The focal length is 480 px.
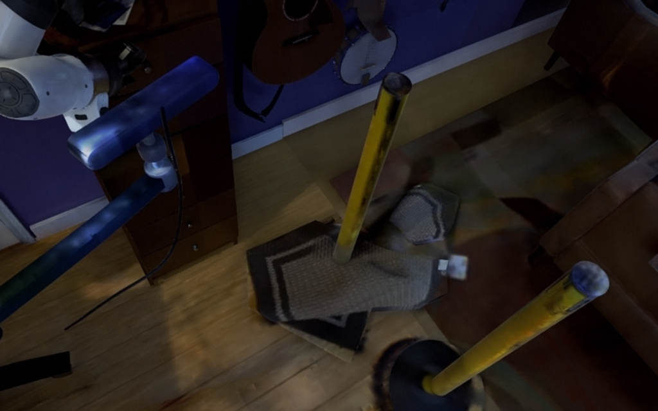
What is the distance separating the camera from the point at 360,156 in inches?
89.52

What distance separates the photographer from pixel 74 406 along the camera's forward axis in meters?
1.585

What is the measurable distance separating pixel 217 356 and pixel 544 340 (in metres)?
1.258

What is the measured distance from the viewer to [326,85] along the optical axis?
7.139 ft

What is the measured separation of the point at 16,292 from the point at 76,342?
1403mm

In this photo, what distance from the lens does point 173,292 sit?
1824 mm

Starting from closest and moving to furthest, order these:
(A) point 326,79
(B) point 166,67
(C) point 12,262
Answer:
(B) point 166,67, (C) point 12,262, (A) point 326,79

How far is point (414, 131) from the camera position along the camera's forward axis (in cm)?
239.7

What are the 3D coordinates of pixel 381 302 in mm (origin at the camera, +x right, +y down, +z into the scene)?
(200, 372, 1842)

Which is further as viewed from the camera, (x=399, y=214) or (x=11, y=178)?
(x=399, y=214)

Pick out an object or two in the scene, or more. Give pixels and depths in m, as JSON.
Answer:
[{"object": "acoustic guitar", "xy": [310, 30], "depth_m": 1.567}, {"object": "banjo", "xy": [369, 47], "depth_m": 1.944}, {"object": "barrier post", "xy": [385, 115], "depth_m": 1.169}]

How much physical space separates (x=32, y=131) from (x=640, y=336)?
2.134 m

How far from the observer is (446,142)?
2376mm

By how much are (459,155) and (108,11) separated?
1746mm

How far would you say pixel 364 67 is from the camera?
2012 millimetres

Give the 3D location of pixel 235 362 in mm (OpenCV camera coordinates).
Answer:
(-333, 560, 1718)

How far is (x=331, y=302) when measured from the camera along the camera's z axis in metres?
1.832

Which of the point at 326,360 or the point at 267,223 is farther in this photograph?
the point at 267,223
